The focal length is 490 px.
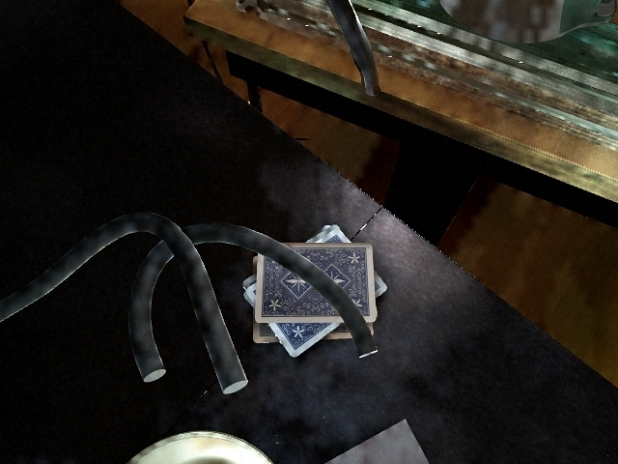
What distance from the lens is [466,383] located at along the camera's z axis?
354 millimetres

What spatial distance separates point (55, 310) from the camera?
1.239 ft

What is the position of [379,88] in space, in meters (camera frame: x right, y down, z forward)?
(0.039, -0.079, 0.270)

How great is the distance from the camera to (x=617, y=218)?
1.628ft

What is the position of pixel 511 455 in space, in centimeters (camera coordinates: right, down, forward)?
(13.8, 15.3, 33.4)

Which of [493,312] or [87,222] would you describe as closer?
[493,312]

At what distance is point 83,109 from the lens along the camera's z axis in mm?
456

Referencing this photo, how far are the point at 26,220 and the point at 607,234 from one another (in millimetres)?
1266

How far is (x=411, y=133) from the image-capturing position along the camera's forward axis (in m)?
0.53

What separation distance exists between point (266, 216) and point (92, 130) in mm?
180

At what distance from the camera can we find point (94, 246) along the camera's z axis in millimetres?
158

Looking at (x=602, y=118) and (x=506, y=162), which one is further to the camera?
(x=506, y=162)

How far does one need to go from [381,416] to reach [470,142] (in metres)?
0.28

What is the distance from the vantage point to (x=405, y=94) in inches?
18.82

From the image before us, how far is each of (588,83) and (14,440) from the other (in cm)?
53.6

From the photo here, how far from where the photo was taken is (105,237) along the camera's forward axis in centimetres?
15.5

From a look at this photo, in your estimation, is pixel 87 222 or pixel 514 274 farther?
pixel 514 274

